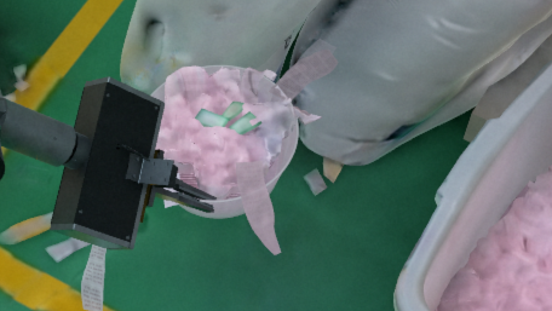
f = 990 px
Depth estimate for point (546, 282), please.
(1) 4 feet
(2) 7 feet
1
What's the depth of point (375, 241) in this frame?
(1) 3 feet
(2) 4 feet
2
distance from point (384, 98) to point (78, 5)?
(1) 2 feet
(2) 1 foot
1
Which has the larger depth value, point (380, 78) or point (36, 144)?
(1) point (380, 78)
(2) point (36, 144)
1
Is point (32, 58) in excess of 3.3 feet from the lens?
(1) Yes
(2) No
1
Work out how far point (384, 98) is from the camera's viewpoint.
(1) 4 feet
(2) 2 feet
(3) 8 feet
1
Is point (78, 5) more than 11 feet from where the picture was taken?
(1) Yes
(2) No
2
Distance from point (32, 58) to point (546, 282)?
(1) 2 feet
(2) 3 feet
2
